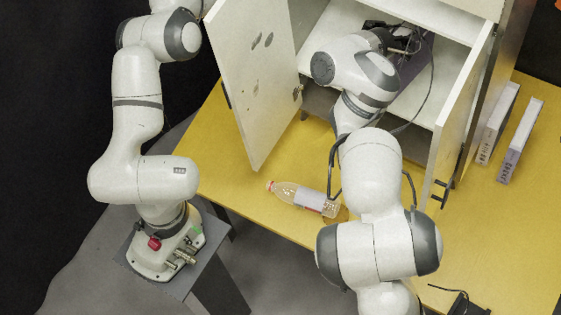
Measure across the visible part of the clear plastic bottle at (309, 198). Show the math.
Physical span ≈ 22.4 cm
Edges: (266, 184), (339, 209)
Apparent span = √((339 − 266)² + (209 − 184)²) = 77 px
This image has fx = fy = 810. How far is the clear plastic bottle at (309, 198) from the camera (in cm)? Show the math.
Distance from the camera = focal length × physical span / apparent span = 810 × 22.4 / 77 = 235.6 cm
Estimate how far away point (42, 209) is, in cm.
277.6
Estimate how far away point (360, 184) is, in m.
1.346
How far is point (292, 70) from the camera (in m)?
2.126
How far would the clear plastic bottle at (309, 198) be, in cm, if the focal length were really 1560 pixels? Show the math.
Distance from the camera = focal length × physical span / apparent span = 1560 × 22.4 / 77 = 453.8 cm
